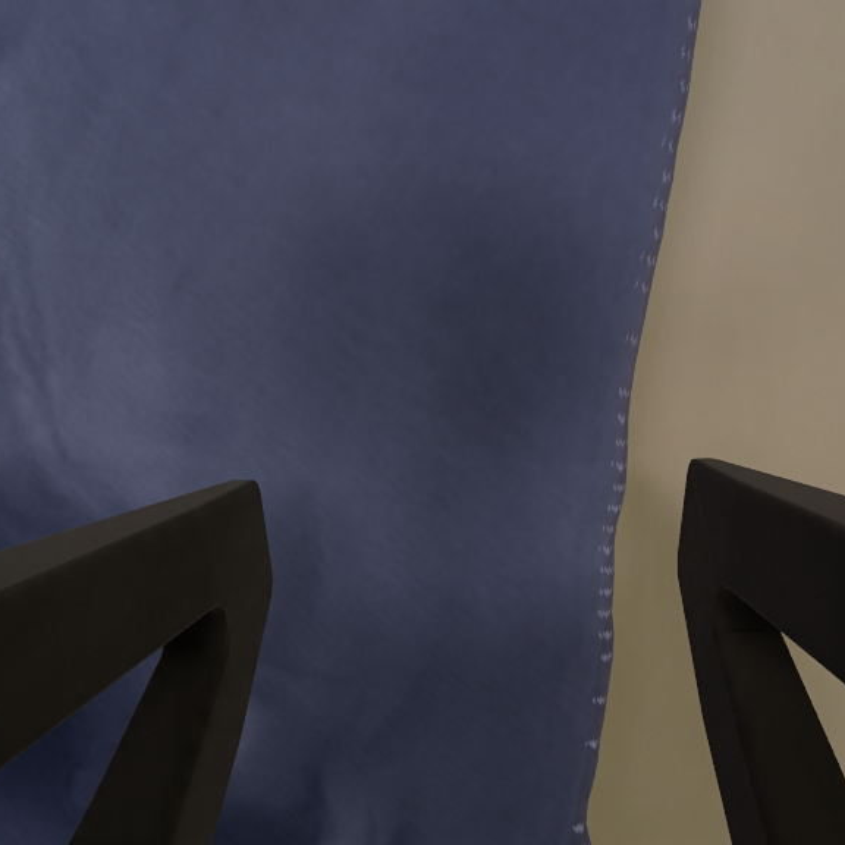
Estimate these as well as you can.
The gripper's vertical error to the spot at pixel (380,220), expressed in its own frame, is 25 mm up.
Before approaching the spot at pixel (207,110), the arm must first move 39 mm to the left and 38 mm up.
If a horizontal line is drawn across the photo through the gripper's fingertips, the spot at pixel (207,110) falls above it.
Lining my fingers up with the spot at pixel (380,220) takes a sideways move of 13 mm to the left.
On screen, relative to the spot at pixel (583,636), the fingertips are higher.
